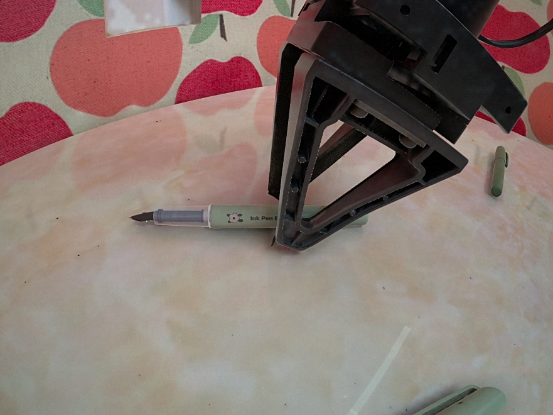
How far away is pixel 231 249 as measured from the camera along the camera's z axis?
0.133 meters

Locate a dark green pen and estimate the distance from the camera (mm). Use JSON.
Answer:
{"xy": [499, 171], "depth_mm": 204}

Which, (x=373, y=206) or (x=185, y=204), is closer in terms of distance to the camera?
(x=373, y=206)

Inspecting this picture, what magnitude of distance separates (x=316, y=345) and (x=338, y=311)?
1.8 centimetres

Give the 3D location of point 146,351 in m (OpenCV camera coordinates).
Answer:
(-0.046, 0.050, 0.086)

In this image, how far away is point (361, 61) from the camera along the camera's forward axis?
0.213 ft

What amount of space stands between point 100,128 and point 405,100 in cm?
31.0

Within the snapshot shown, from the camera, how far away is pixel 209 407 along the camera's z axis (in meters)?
0.073

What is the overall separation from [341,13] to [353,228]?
0.106m

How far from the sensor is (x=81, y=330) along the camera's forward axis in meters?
0.088

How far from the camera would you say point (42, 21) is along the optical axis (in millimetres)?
202

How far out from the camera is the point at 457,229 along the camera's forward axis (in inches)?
6.00

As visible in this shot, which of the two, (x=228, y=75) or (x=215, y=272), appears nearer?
(x=215, y=272)

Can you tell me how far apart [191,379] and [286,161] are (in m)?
0.080

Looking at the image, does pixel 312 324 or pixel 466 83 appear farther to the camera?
pixel 312 324

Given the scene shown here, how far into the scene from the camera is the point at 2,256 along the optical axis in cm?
11.1

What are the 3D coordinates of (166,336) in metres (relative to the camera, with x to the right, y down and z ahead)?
(-0.040, 0.046, 0.092)

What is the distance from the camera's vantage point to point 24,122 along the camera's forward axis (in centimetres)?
23.5
